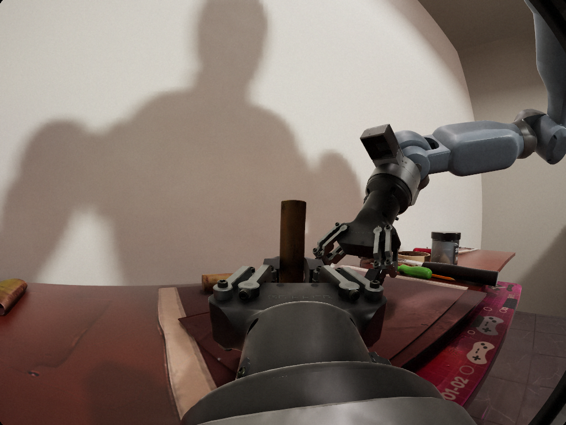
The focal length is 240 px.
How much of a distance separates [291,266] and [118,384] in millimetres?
169

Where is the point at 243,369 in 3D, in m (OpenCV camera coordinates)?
(-0.011, 0.044, 0.058)

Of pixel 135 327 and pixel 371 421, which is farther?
pixel 135 327

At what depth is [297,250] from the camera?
21.0 centimetres

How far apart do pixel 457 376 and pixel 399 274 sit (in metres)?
0.32

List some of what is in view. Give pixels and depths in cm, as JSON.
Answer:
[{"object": "green screwdriver", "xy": [420, 275], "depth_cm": 37.6}]

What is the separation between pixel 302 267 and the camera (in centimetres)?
21.5

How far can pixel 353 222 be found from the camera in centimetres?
31.4

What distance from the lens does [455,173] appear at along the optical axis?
33.2 centimetres

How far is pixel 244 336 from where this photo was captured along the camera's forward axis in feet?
0.31

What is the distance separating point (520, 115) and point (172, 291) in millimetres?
710

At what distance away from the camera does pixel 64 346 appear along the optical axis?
0.12 m

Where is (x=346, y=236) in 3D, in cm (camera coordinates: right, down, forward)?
(8.2, 3.1, 30.1)

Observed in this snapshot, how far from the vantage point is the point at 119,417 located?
0.08 meters

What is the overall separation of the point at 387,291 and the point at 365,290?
233mm

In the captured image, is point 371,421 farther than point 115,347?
No

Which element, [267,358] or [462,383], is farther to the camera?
[462,383]

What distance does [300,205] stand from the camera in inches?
8.29
